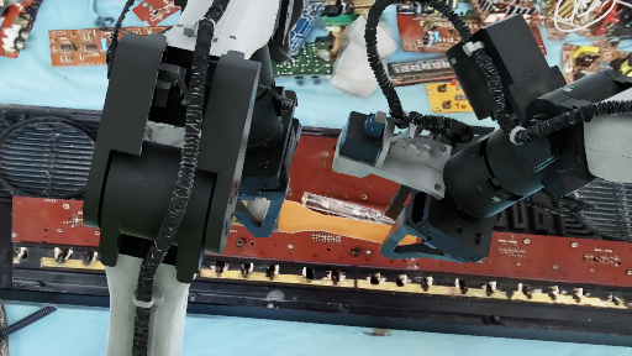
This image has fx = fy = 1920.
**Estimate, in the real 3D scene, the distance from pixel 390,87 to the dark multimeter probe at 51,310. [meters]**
0.38m

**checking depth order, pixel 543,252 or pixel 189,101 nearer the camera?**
Pixel 189,101

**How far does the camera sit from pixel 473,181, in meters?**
1.49m

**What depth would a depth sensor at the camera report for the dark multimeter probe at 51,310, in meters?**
1.64m

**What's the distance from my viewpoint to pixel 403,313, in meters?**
1.67m

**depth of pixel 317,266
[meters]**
1.69m

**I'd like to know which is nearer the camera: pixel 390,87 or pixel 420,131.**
Pixel 390,87

